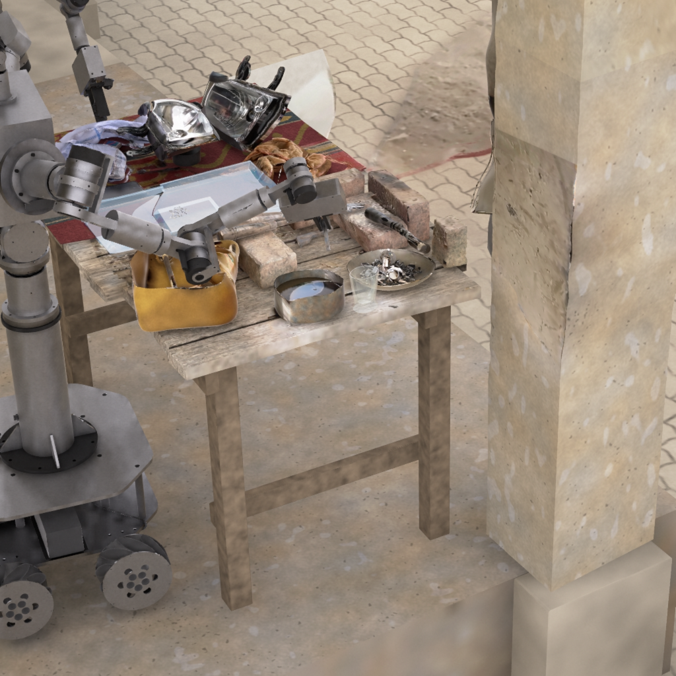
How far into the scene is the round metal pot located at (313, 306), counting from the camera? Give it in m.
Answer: 4.13 m
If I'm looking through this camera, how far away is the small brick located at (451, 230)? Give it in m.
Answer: 4.30 m
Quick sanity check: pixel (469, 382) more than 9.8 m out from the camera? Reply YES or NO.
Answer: NO
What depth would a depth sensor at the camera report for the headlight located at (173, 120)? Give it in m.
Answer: 4.90 m
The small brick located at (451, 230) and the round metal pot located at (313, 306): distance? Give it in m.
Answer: 0.41 m
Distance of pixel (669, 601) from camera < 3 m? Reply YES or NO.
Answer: NO
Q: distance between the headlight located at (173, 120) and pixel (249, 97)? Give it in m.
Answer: 0.23 m
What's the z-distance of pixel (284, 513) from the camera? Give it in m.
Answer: 4.84 m
